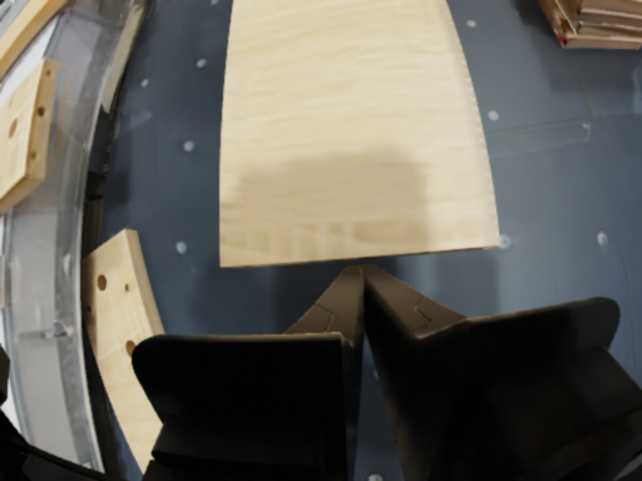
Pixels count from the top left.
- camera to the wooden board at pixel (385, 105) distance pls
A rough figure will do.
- Somewhere near 10 cm.
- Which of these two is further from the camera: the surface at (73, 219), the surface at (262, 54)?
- The surface at (73, 219) sits farther back.
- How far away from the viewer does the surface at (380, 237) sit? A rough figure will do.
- Estimated at 10 cm.
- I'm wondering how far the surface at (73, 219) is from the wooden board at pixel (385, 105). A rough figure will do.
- approx 26 cm
